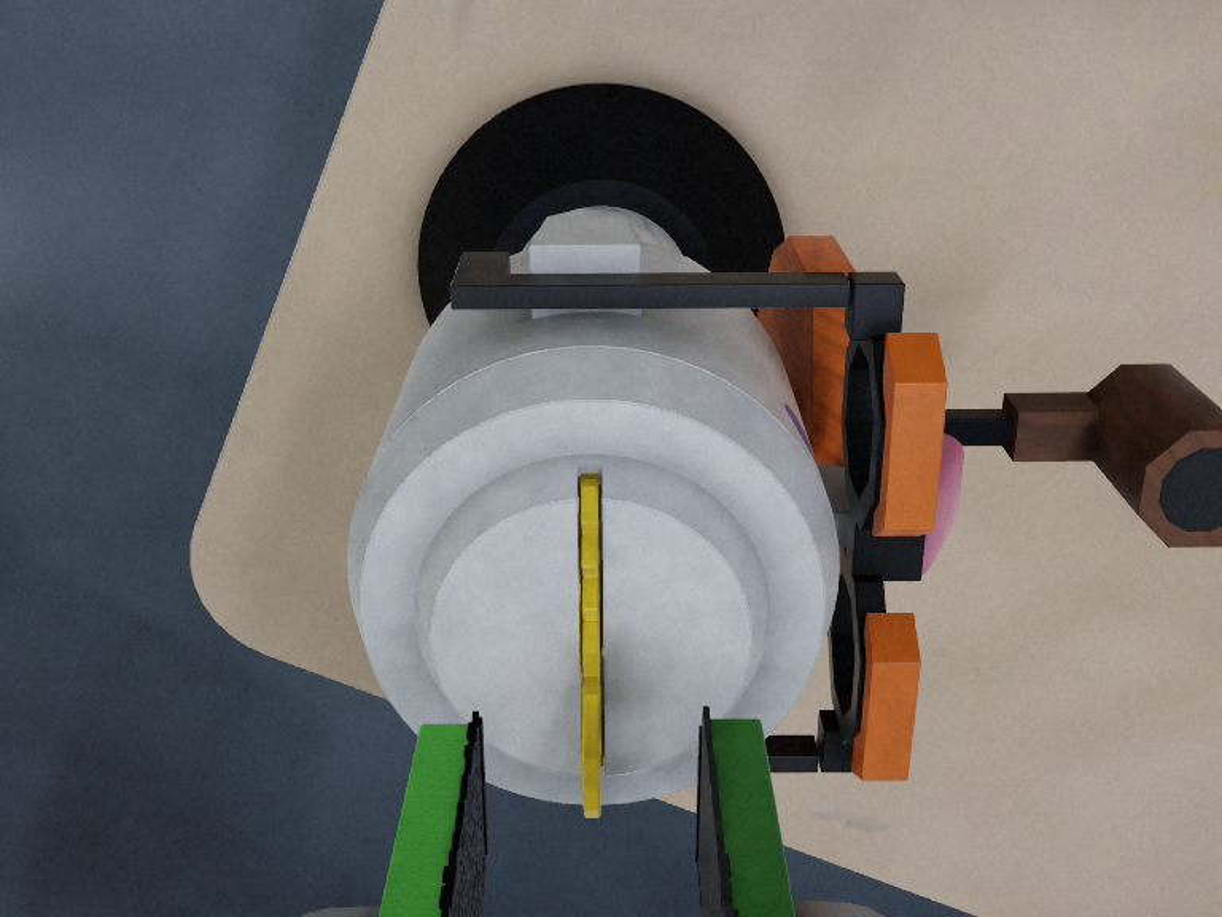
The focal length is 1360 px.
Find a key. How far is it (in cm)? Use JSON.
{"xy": [591, 682], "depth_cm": 19.9}
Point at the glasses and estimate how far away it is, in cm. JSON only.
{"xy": [895, 521], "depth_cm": 20.9}
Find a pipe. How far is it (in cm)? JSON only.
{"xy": [1181, 443], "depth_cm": 24.6}
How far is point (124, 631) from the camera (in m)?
1.486
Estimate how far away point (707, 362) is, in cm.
21.1
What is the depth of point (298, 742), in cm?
154.5
